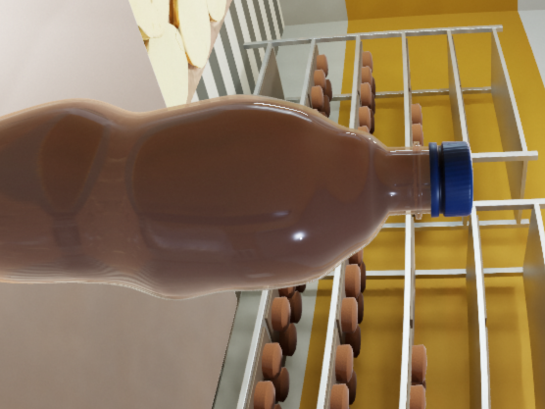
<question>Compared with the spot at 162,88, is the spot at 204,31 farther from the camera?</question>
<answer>yes</answer>
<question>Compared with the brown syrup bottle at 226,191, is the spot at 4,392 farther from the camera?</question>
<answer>yes</answer>
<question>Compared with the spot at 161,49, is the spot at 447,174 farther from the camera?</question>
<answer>no</answer>
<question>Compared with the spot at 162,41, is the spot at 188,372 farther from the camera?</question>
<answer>no</answer>
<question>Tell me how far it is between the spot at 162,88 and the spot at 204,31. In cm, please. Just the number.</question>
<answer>21</answer>
